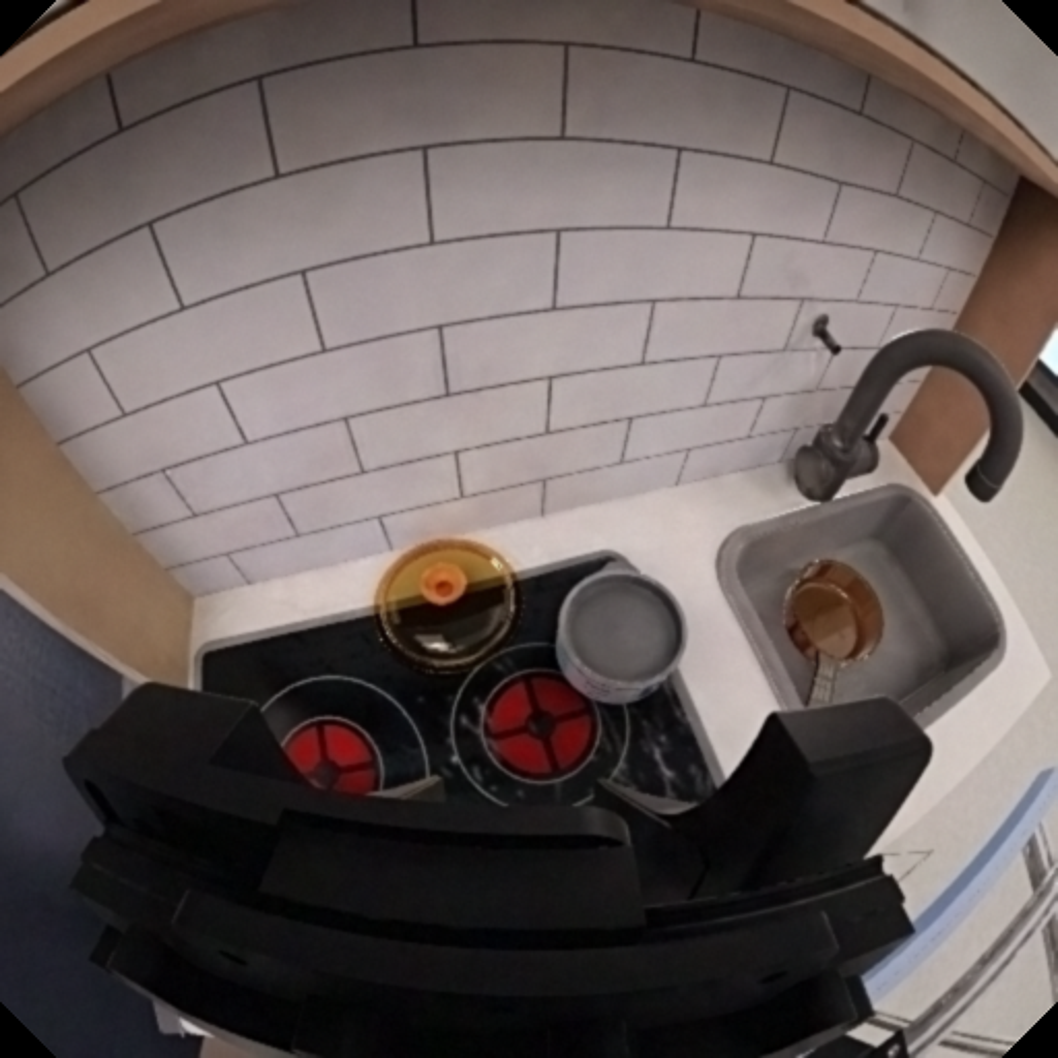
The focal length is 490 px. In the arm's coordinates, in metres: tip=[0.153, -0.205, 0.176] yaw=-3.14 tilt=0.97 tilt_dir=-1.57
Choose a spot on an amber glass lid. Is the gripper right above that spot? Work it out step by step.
Amber glass lid: pixel (451, 614)
Where the gripper would land: (520, 803)
Gap right in the image ~ -0.038 m
Gap up in the image ~ 0.094 m
Image right, in the arm's axes = (cos(yaw), sin(yaw)) = (cos(-3.14), sin(-3.14)) = (-1.000, -0.002)
Image up, in the arm's axes = (-sin(yaw), cos(yaw)) = (0.002, -1.000)
Move = gap right * image right + gap up * image up = -0.038 * (-1.000, -0.002) + 0.094 * (0.002, -1.000) = (0.038, -0.094) m
Target = tip + move = (0.153, -0.205) + (0.038, -0.094) = (0.191, -0.299) m
Distance to move = sqrt(0.038**2 + (-0.094)**2) = 0.101 m
Lined up (within 0.02 m)? 0.101 >= 0.02, so no
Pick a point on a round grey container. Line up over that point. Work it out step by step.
Round grey container: pixel (623, 658)
Where the gripper would land: (520, 803)
Gap right in the image ~ 0.050 m
Gap up in the image ~ 0.070 m
Image right, in the arm's axes = (cos(yaw), sin(yaw)) = (cos(-3.14), sin(-3.14)) = (-1.000, -0.002)
Image up, in the arm's axes = (-sin(yaw), cos(yaw)) = (0.002, -1.000)
Move = gap right * image right + gap up * image up = 0.050 * (-1.000, -0.002) + 0.070 * (0.002, -1.000) = (-0.050, -0.070) m
Target = tip + move = (0.153, -0.205) + (-0.050, -0.070) = (0.103, -0.275) m
Distance to move = sqrt((-0.050)**2 + (-0.070)**2) = 0.086 m
Lined up already (within 0.02 m)? 0.086 >= 0.02, so no
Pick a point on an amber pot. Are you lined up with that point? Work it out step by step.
Amber pot: pixel (833, 618)
Where the gripper would land: (520, 803)
Gap right in the image ~ 0.248 m
Gap up in the image ~ 0.126 m
Image right, in the arm's axes = (cos(yaw), sin(yaw)) = (cos(-3.14), sin(-3.14)) = (-1.000, -0.002)
Image up, in the arm's axes = (-sin(yaw), cos(yaw)) = (0.002, -1.000)
Move = gap right * image right + gap up * image up = 0.248 * (-1.000, -0.002) + 0.126 * (0.002, -1.000) = (-0.248, -0.126) m
Target = tip + move = (0.153, -0.205) + (-0.248, -0.126) = (-0.095, -0.331) m
Distance to move = sqrt((-0.248)**2 + (-0.126)**2) = 0.278 m
Lined up (within 0.02 m)? 0.278 >= 0.02, so no
